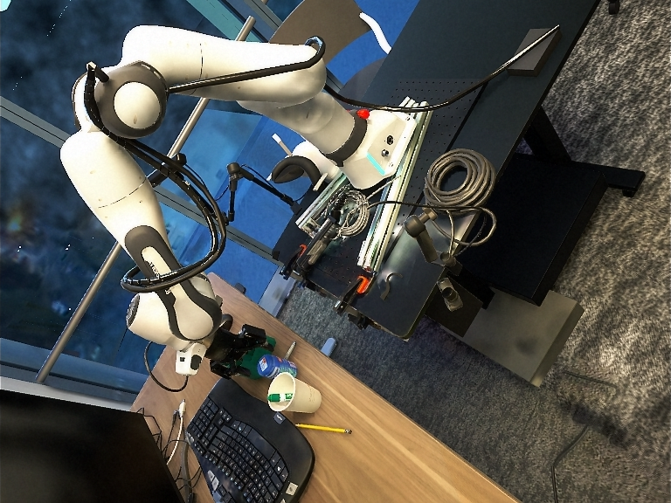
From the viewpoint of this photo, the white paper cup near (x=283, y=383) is 110.8 centimetres away.
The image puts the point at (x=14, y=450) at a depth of 100.2 centimetres.
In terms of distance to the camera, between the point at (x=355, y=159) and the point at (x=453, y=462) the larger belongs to the point at (x=355, y=159).
